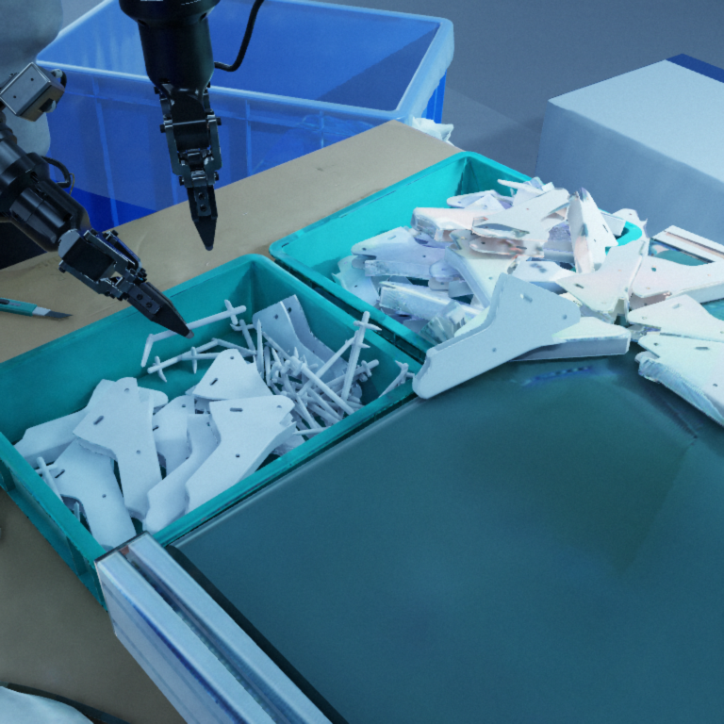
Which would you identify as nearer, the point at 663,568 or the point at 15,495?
the point at 663,568

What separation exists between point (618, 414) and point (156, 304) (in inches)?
15.46

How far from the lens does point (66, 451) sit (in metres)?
0.831

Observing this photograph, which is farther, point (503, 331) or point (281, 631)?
point (503, 331)

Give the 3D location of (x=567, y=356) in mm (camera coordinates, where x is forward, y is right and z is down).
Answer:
(805, 177, -4)

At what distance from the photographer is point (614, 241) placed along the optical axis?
3.325 feet

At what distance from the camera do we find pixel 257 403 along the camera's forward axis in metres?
0.820

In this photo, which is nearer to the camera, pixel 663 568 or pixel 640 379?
pixel 663 568

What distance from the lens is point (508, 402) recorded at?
0.762m

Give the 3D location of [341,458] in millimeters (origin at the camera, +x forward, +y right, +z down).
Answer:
(712, -15, 74)

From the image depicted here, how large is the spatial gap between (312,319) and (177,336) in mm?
140

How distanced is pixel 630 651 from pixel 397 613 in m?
0.144

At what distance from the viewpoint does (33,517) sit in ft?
2.610

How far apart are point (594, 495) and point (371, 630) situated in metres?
0.199

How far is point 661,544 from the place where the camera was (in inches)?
25.05

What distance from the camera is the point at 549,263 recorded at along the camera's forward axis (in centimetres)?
95.1

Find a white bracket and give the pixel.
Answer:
(253, 441)

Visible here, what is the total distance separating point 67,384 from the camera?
879 mm
